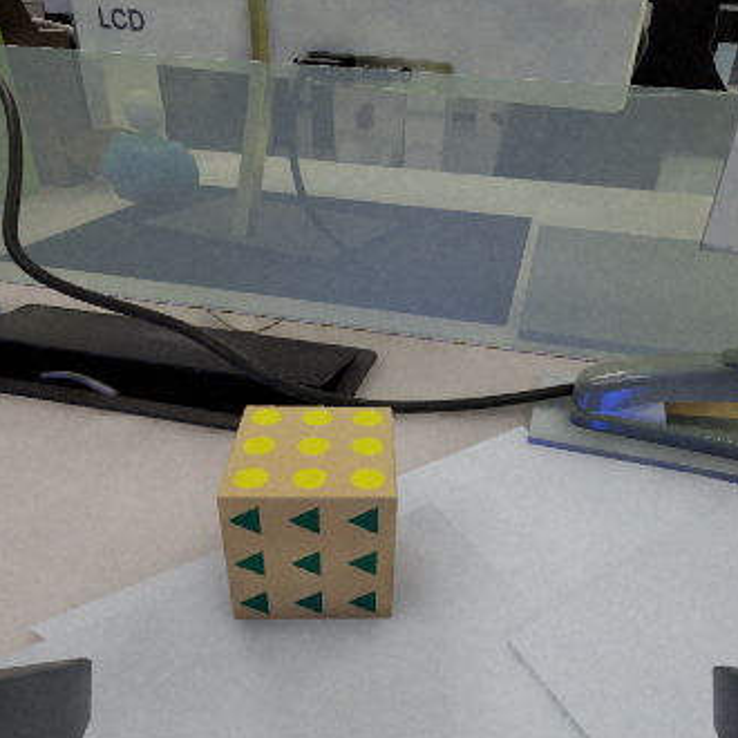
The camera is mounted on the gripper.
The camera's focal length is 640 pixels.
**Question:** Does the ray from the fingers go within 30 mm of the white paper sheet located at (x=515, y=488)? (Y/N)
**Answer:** N.

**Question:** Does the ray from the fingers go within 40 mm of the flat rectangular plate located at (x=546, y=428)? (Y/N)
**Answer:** N.

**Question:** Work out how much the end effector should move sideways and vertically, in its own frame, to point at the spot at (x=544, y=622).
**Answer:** 52 mm right and 25 mm down.

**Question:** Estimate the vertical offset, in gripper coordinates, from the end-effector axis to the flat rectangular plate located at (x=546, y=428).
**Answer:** 51 mm up.

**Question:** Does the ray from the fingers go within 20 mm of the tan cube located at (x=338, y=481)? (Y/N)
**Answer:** N.

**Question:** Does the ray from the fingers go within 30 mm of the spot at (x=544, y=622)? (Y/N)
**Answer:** N.

